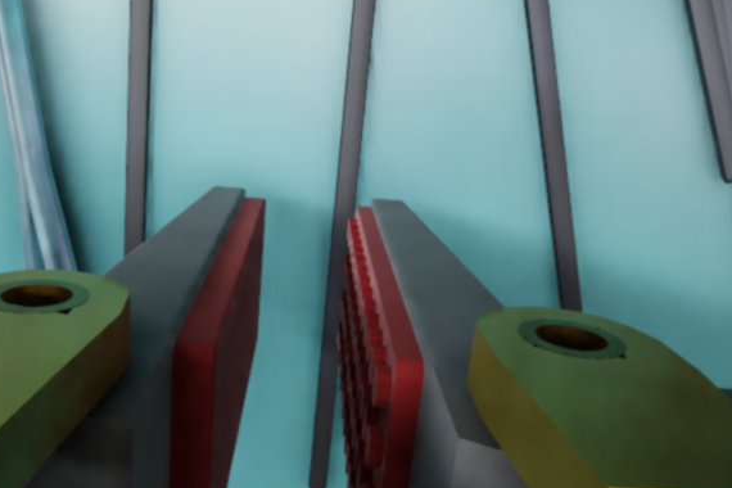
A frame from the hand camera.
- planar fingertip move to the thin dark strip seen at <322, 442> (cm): 0 right, then 4 down
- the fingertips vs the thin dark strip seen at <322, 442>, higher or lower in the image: higher
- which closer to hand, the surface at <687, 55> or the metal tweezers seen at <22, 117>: metal tweezers seen at <22, 117>
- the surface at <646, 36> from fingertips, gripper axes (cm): 5 right, then 3 up, then 2 forward
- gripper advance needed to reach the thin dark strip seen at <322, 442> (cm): 2
